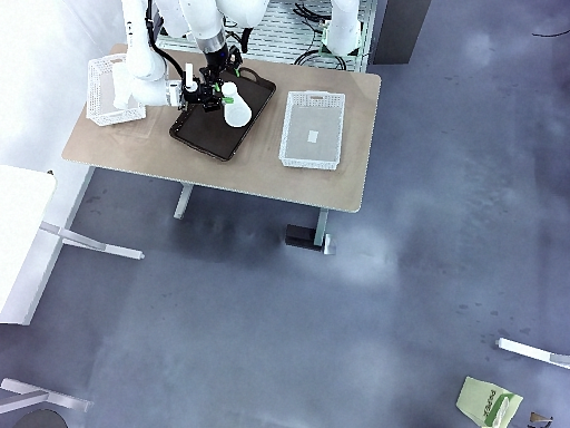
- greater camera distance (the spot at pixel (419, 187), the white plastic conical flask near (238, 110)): The spot at pixel (419, 187)
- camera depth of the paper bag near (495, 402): 1.42 meters
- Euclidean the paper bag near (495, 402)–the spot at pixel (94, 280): 2.25 meters
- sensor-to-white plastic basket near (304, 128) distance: 1.28 meters
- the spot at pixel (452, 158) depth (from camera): 2.16 meters
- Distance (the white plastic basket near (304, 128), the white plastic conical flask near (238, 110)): 0.26 meters
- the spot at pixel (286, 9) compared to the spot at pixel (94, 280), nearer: The spot at pixel (286, 9)
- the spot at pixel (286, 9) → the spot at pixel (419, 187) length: 1.30 meters
